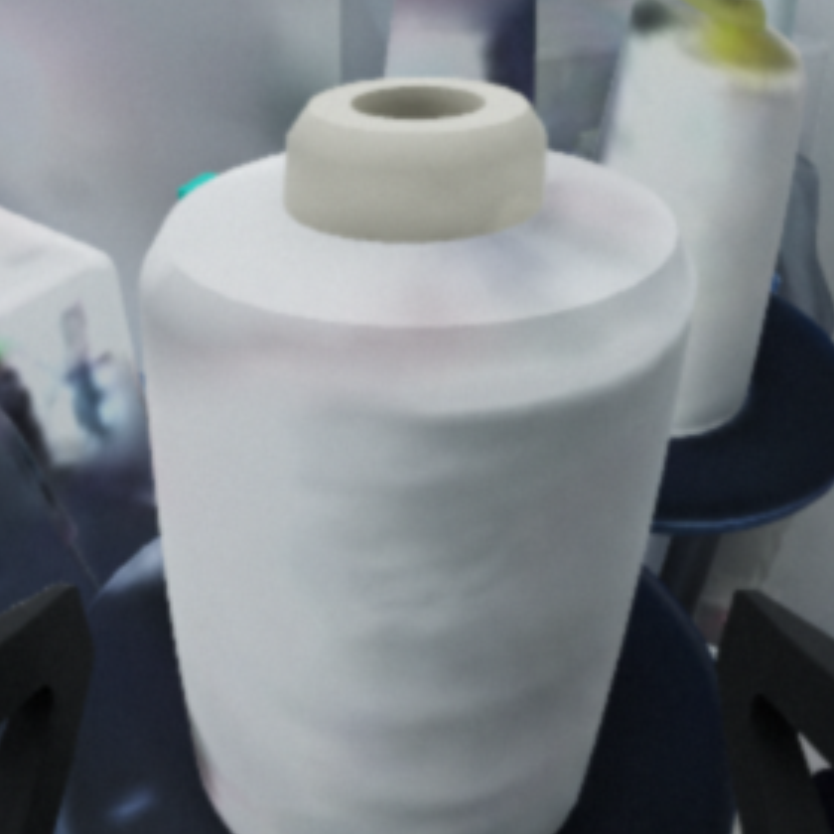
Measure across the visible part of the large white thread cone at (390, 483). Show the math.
Actual size ≈ 5.6 cm
Opposite edges: (149, 435), (649, 535)
Size in pixels = √((649 − 149)² + (535 − 435)²) = 510 px
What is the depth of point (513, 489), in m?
0.08
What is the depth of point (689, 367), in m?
0.23
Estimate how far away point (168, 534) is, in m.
0.10
